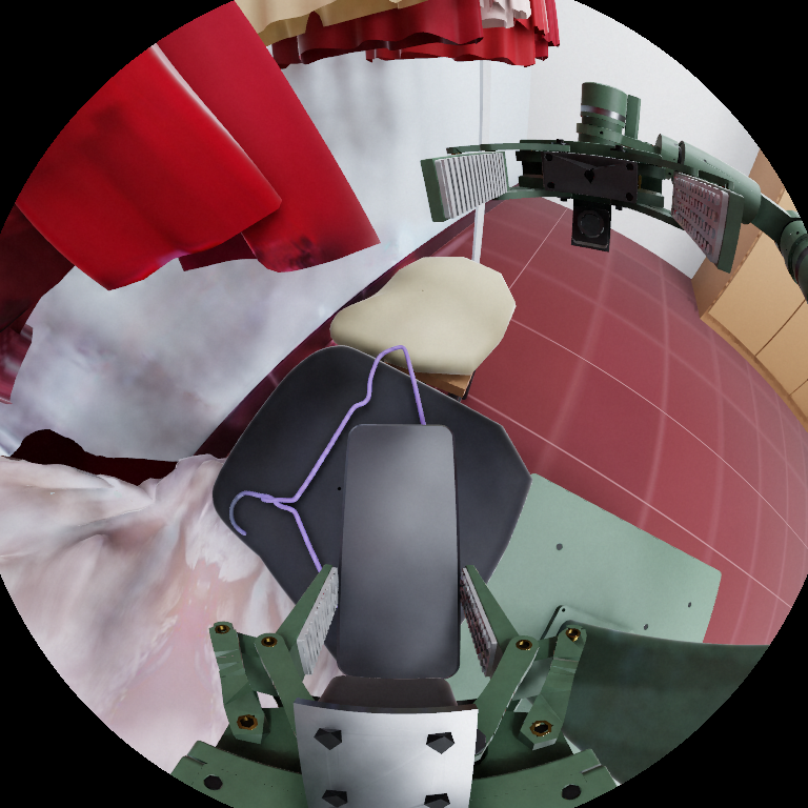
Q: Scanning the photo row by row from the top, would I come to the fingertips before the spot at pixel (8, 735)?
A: Yes.
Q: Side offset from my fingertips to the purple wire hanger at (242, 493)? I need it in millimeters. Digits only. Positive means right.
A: -191
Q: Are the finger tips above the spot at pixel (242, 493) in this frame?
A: No.
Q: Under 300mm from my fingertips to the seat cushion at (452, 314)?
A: No.
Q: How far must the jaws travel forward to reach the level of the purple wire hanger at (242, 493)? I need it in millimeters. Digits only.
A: 159
